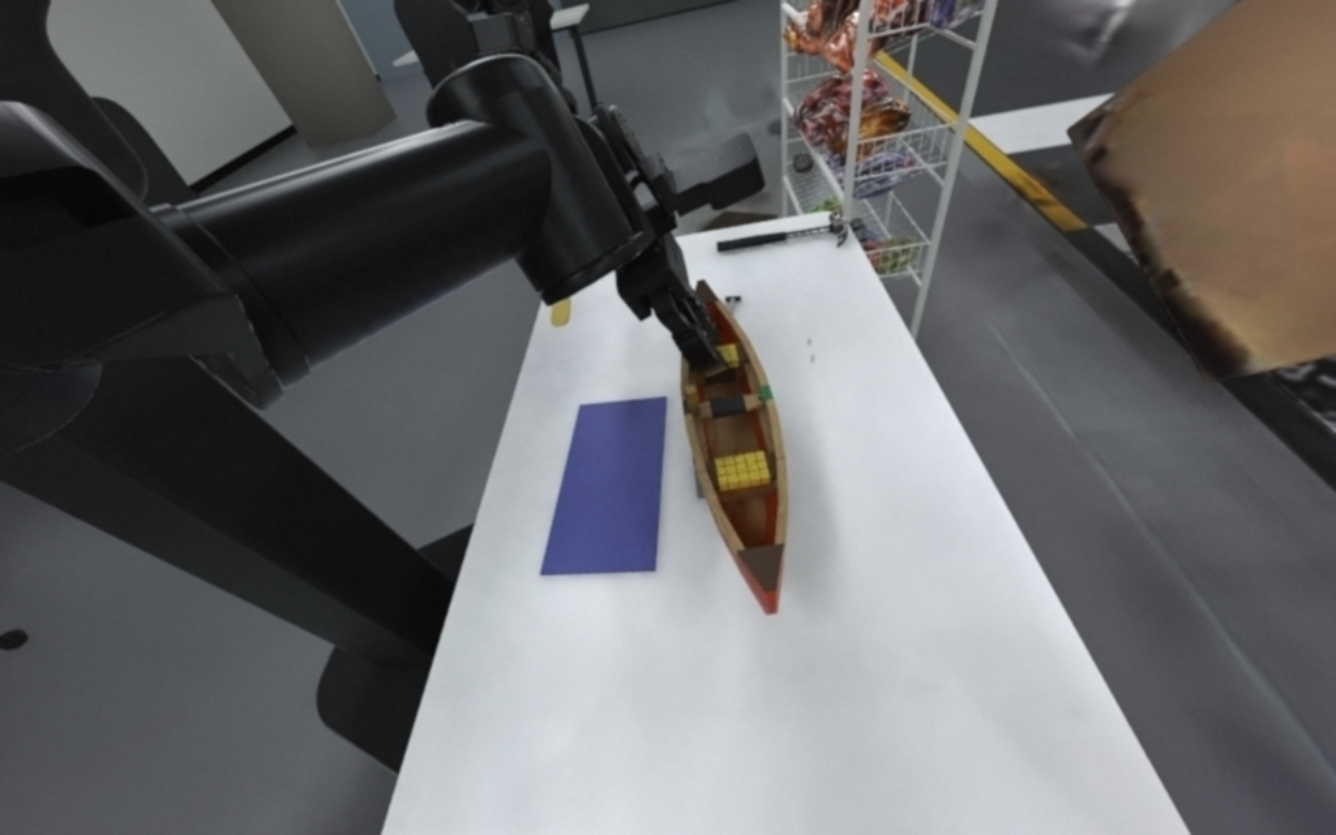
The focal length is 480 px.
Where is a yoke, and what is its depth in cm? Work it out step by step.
Pixel: (719, 411)
Endpoints: (699, 410), (763, 400)
Size in pixels = sqrt((763 - 699)^2 + (410 - 400)^2) = 65 px
True size ≈ 6.7 cm
Depth = focal length * true size / size in pixels = 480 * 6.7 / 65 = 49.5 cm
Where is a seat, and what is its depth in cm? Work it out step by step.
Pixel: (759, 470)
Endpoints: (708, 476), (775, 465)
Size in pixels = sqrt((775 - 708)^2 + (476 - 465)^2) = 68 px
True size ≈ 6.2 cm
Depth = focal length * true size / size in pixels = 480 * 6.2 / 68 = 43.8 cm
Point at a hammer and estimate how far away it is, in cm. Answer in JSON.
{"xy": [749, 242], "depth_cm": 91.0}
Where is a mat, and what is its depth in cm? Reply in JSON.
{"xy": [626, 518], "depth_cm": 56.0}
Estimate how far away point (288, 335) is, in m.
0.19
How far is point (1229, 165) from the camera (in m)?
1.44
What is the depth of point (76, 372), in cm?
19.0
